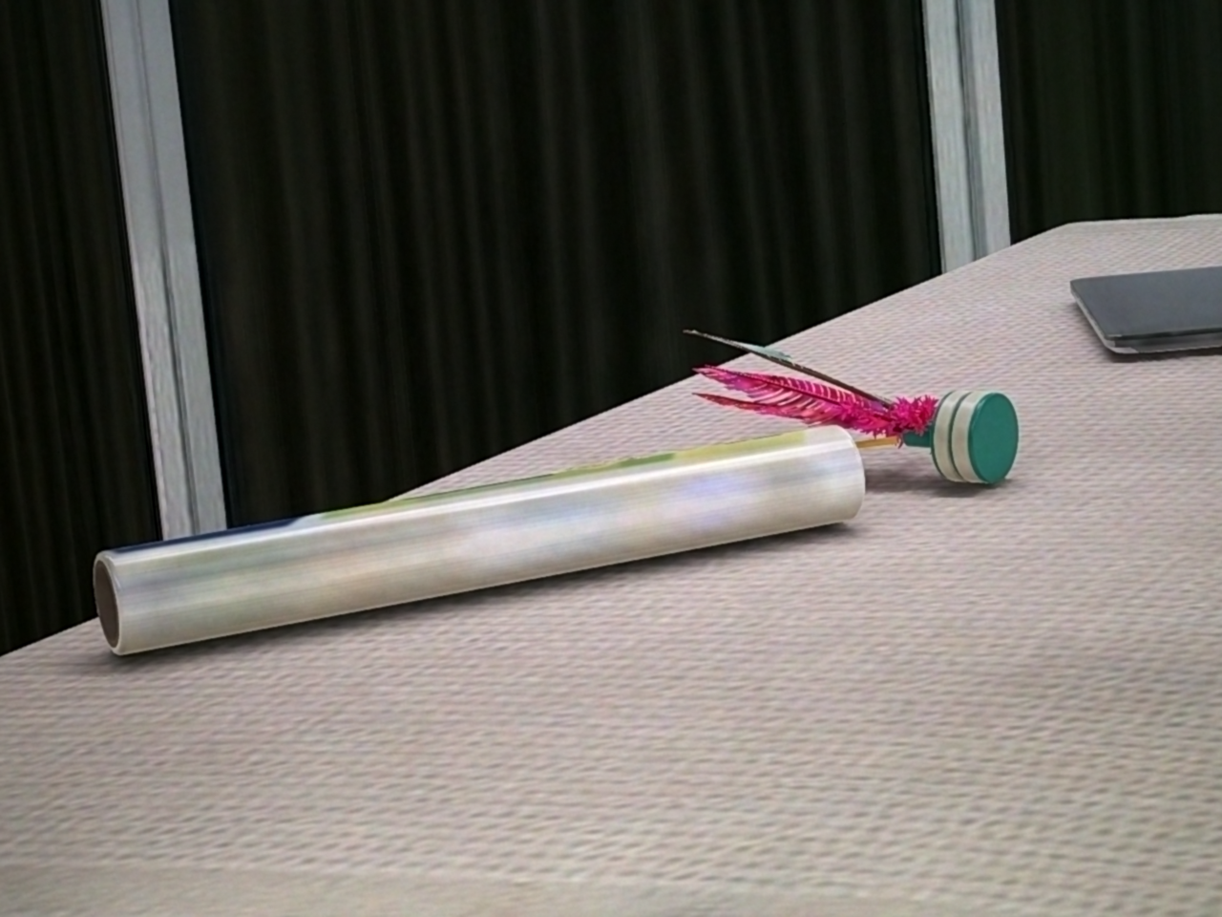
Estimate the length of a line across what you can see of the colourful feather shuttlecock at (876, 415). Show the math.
Physical size ≈ 12.7 cm
Edges: (726, 385), (1017, 445)
Size in the image = sqrt((1017 - 726)^2 + (445 - 385)^2) = 297 px
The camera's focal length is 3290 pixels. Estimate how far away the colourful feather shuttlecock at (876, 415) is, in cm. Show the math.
Depth = focal length * physical size / size in the image = 3290 * 12.7 / 297 = 140.7 cm
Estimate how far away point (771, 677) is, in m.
1.080
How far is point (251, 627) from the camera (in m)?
1.199
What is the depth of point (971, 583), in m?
1.184
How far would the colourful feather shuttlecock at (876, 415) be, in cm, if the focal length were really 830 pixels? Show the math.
Depth = focal length * physical size / size in the image = 830 * 12.7 / 297 = 35.5 cm
